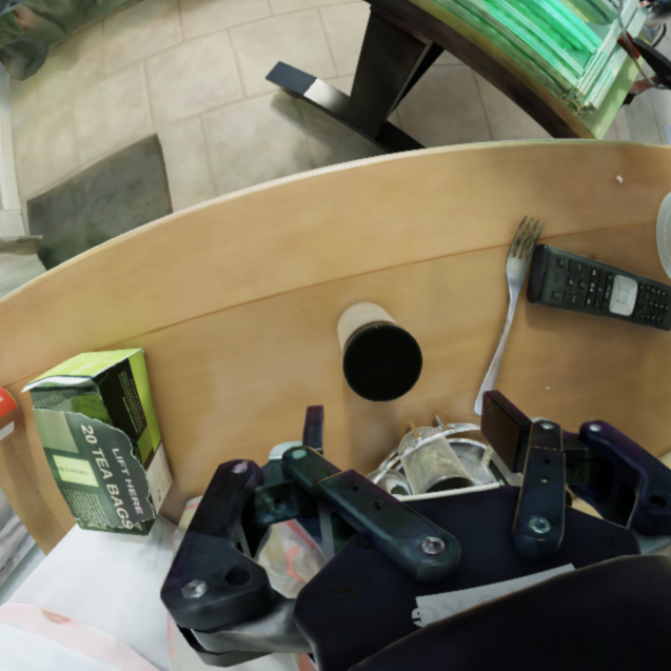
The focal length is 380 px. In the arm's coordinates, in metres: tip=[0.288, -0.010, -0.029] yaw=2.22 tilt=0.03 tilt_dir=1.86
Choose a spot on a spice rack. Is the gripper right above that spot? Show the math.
Spice rack: pixel (461, 446)
Spot straight below the gripper: (388, 381)
Error right in the picture: about 0.082 m
Error up in the picture: about -0.102 m
Picture right, in the arm's axes = (cos(yaw), sin(yaw)) = (cos(2.22), sin(2.22)) = (-0.605, 0.797)
Picture up, in the arm's axes = (-sin(yaw), cos(yaw)) = (-0.797, -0.605)
Move = error right * picture right + error up * picture up = 0.082 * (-0.605, 0.797) + (-0.102) * (-0.797, -0.605) = (0.032, 0.127) m
Goal = tip + move = (0.288, -0.010) + (0.032, 0.127) = (0.320, 0.117) m
Length of the move = sqrt(0.032^2 + 0.127^2) = 0.131 m
Lined up (within 0.02 m)? 0.131 >= 0.02, so no
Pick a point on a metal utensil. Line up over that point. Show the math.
Metal utensil: pixel (519, 271)
Spot straight below the gripper: (388, 381)
Error right in the picture: about 0.131 m
Error up in the picture: about 0.053 m
Picture right, in the arm's axes = (cos(yaw), sin(yaw)) = (cos(2.22), sin(2.22)) = (-0.605, 0.797)
Picture up, in the arm's axes = (-sin(yaw), cos(yaw)) = (-0.797, -0.605)
Move = error right * picture right + error up * picture up = 0.131 * (-0.605, 0.797) + 0.053 * (-0.797, -0.605) = (-0.121, 0.072) m
Goal = tip + move = (0.288, -0.010) + (-0.121, 0.072) = (0.167, 0.062) m
Length of the move = sqrt((-0.121)^2 + 0.072^2) = 0.141 m
Lined up already (within 0.02 m)? 0.141 >= 0.02, so no
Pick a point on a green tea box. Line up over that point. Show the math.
Green tea box: pixel (110, 395)
Spot straight below the gripper: (388, 381)
Error right in the picture: about -0.185 m
Error up in the picture: about -0.005 m
Picture right, in the arm's axes = (cos(yaw), sin(yaw)) = (cos(2.22), sin(2.22)) = (-0.605, 0.797)
Picture up, in the arm's axes = (-sin(yaw), cos(yaw)) = (-0.797, -0.605)
Move = error right * picture right + error up * picture up = -0.185 * (-0.605, 0.797) + (-0.005) * (-0.797, -0.605) = (0.116, -0.144) m
Goal = tip + move = (0.288, -0.010) + (0.116, -0.144) = (0.404, -0.154) m
Length of the move = sqrt(0.116^2 + (-0.144)^2) = 0.185 m
Lined up already (within 0.02 m)? 0.185 >= 0.02, so no
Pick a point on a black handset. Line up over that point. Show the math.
Black handset: pixel (656, 310)
Spot straight below the gripper: (388, 381)
Error right in the picture: about 0.289 m
Error up in the picture: about 0.022 m
Picture right, in the arm's axes = (cos(yaw), sin(yaw)) = (cos(2.22), sin(2.22)) = (-0.605, 0.797)
Picture up, in the arm's axes = (-sin(yaw), cos(yaw)) = (-0.797, -0.605)
Move = error right * picture right + error up * picture up = 0.289 * (-0.605, 0.797) + 0.022 * (-0.797, -0.605) = (-0.192, 0.217) m
Goal = tip + move = (0.288, -0.010) + (-0.192, 0.217) = (0.096, 0.207) m
Length of the move = sqrt((-0.192)^2 + 0.217^2) = 0.290 m
Lined up already (within 0.02 m)? 0.290 >= 0.02, so no
